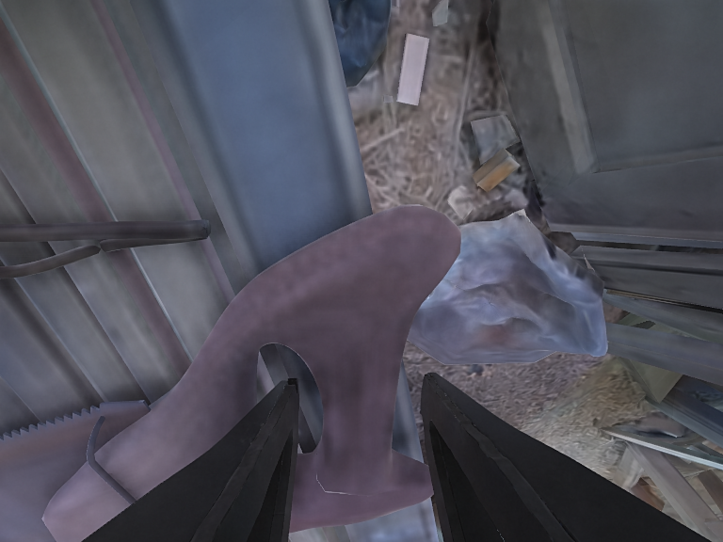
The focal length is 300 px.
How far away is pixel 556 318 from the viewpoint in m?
0.436

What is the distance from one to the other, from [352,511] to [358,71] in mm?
404

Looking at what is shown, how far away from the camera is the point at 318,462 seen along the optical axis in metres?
0.097

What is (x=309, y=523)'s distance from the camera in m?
0.099

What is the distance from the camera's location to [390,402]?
0.082 meters

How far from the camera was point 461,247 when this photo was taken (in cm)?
44.0

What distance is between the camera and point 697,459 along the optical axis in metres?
0.553

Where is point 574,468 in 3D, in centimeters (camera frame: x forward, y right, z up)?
(4.7, 3.3, -3.1)

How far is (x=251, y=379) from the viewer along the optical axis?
0.287 ft

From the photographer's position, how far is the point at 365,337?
0.073m

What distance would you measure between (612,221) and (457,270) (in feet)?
0.606

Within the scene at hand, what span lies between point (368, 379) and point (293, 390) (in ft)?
0.075

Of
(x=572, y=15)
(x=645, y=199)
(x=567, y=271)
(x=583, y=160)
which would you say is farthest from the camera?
(x=567, y=271)

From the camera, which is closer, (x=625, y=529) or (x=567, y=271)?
(x=625, y=529)

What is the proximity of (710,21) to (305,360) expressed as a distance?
35.8 cm

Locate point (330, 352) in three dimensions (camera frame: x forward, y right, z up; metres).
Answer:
(0.074, -0.007, -0.020)

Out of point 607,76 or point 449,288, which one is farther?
point 449,288
